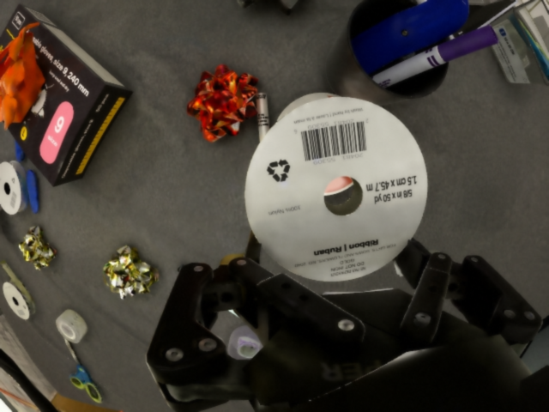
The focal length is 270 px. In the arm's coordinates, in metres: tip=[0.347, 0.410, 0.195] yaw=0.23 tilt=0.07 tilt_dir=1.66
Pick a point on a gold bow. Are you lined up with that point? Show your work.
Gold bow: pixel (124, 279)
Where the gripper would land: (307, 196)
Error right in the picture ≈ -0.217 m
Error up in the picture ≈ -0.096 m
Picture right, in the arm's axes = (cos(yaw), sin(yaw)) = (cos(0.23), sin(0.23)) = (0.974, 0.228)
Picture up, in the arm's axes = (-sin(yaw), cos(yaw)) = (-0.228, 0.974)
Move = error right × picture right + error up × picture up = -0.217 × (0.974, 0.228) + (-0.096) × (-0.228, 0.974) = (-0.189, -0.143) m
New position = tip + move = (0.347, 0.410) + (-0.189, -0.143) = (0.158, 0.267) m
Length of the move = √((-0.189)² + (-0.143)²) = 0.237 m
Lined up (within 0.02 m)? 0.237 ≥ 0.02, so no
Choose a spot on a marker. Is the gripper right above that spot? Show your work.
Marker: pixel (425, 64)
Where the gripper would land: (307, 196)
Error right in the picture ≈ 0.076 m
Error up in the picture ≈ 0.125 m
Picture right, in the arm's axes = (cos(yaw), sin(yaw)) = (cos(0.23), sin(0.23)) = (0.974, 0.228)
Picture up, in the arm's axes = (-sin(yaw), cos(yaw)) = (-0.228, 0.974)
Move = error right × picture right + error up × picture up = 0.076 × (0.974, 0.228) + 0.125 × (-0.228, 0.974) = (0.046, 0.139) m
New position = tip + move = (0.347, 0.410) + (0.046, 0.139) = (0.393, 0.549) m
Length of the move = √(0.046² + 0.139²) = 0.146 m
Lined up (within 0.02 m)? 0.146 ≥ 0.02, so no
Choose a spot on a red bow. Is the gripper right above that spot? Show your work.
Red bow: pixel (232, 89)
Where the gripper would land: (307, 196)
Error right in the picture ≈ -0.075 m
Error up in the picture ≈ 0.108 m
Picture right, in the arm's axes = (cos(yaw), sin(yaw)) = (cos(0.23), sin(0.23)) = (0.974, 0.228)
Picture up, in the arm's axes = (-sin(yaw), cos(yaw)) = (-0.228, 0.974)
Move = error right × picture right + error up × picture up = -0.075 × (0.974, 0.228) + 0.108 × (-0.228, 0.974) = (-0.098, 0.088) m
New position = tip + move = (0.347, 0.410) + (-0.098, 0.088) = (0.249, 0.498) m
Length of the move = √((-0.098)² + 0.088²) = 0.132 m
Lined up (within 0.02 m)? 0.132 ≥ 0.02, so no
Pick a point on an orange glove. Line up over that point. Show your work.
Orange glove: pixel (13, 79)
Where the gripper would land: (307, 196)
Error right in the picture ≈ -0.294 m
Error up in the picture ≈ 0.143 m
Picture right, in the arm's axes = (cos(yaw), sin(yaw)) = (cos(0.23), sin(0.23)) = (0.974, 0.228)
Picture up, in the arm's axes = (-sin(yaw), cos(yaw)) = (-0.228, 0.974)
Move = error right × picture right + error up × picture up = -0.294 × (0.974, 0.228) + 0.143 × (-0.228, 0.974) = (-0.319, 0.072) m
New position = tip + move = (0.347, 0.410) + (-0.319, 0.072) = (0.028, 0.482) m
Length of the move = √((-0.319)² + 0.072²) = 0.327 m
Lined up to begin with (within 0.02 m)? 0.327 ≥ 0.02, so no
